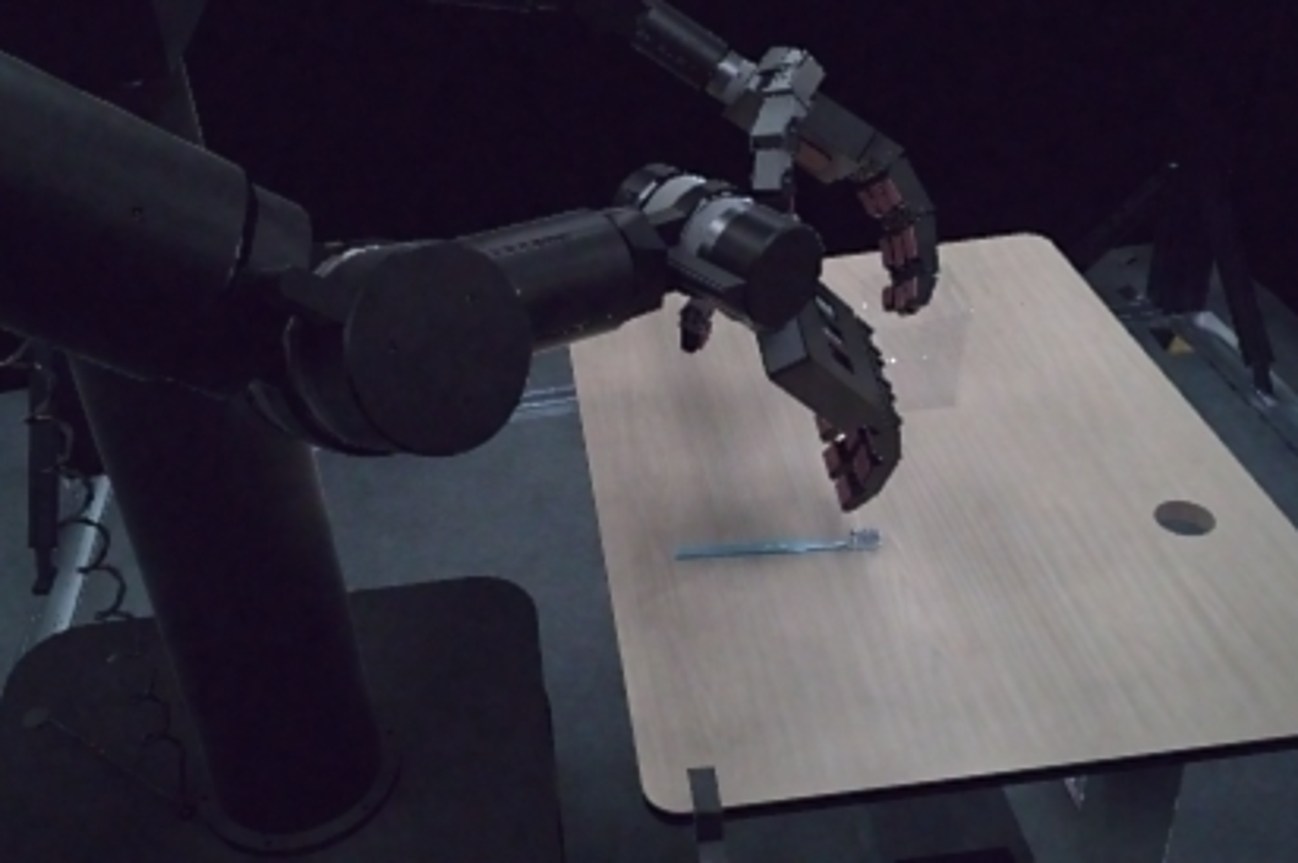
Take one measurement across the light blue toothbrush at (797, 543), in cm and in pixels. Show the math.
True size ≈ 18.1 cm
Edge pixels: (674, 550), (878, 539)
Size in pixels = sqrt((878 - 674)^2 + (550 - 539)^2) = 204 px
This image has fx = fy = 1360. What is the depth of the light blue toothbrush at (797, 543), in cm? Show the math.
Depth = focal length * true size / size in pixels = 1360 * 18.1 / 204 = 120.7 cm
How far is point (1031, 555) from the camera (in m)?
1.195
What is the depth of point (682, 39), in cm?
132.3
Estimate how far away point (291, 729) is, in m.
1.217
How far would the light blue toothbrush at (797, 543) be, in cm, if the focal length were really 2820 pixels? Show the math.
Depth = focal length * true size / size in pixels = 2820 * 18.1 / 204 = 250.2 cm
